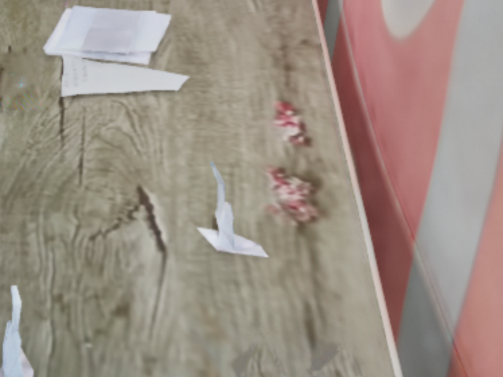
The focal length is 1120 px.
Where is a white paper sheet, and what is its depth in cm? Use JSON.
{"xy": [75, 78], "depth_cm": 93.8}
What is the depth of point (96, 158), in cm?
85.6
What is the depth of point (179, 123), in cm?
90.2
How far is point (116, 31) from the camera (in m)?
1.000
